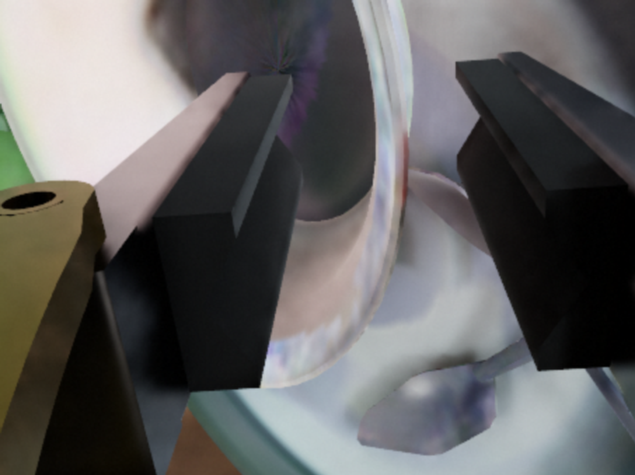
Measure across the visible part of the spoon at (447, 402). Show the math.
Real size ≈ 2.4 cm
Edge pixels: (431, 369), (466, 440)
Size in the image = √((466 - 431)² + (440 - 369)²) = 79 px
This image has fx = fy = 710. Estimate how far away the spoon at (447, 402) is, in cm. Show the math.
Depth = focal length · real size / size in the image = 710 · 2.4 / 79 = 21.6 cm
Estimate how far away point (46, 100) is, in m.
0.205
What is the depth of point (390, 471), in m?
0.244
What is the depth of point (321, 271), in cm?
18.5
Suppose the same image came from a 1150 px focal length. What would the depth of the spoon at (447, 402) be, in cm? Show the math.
Depth = focal length · real size / size in the image = 1150 · 2.4 / 79 = 34.9 cm
